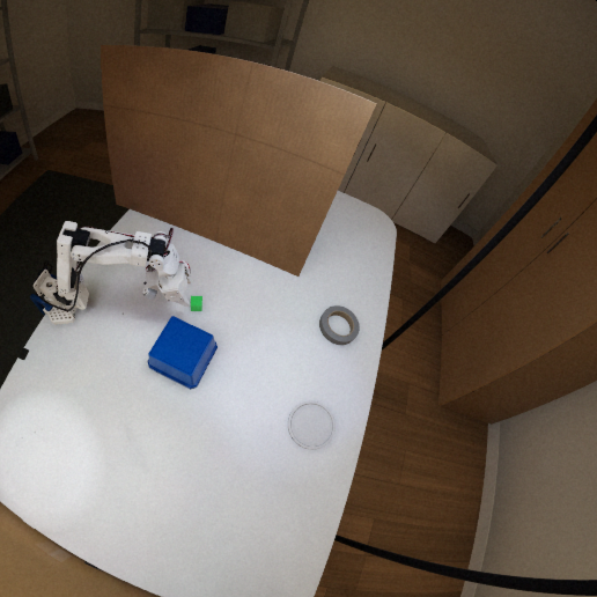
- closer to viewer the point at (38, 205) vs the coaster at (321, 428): the coaster at (321, 428)
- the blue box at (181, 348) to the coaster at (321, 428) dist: 31.7 centimetres
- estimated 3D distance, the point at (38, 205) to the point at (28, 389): 181.6 centimetres
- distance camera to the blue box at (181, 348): 54.9 centimetres
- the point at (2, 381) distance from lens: 96.9 centimetres
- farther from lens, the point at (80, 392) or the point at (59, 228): the point at (59, 228)
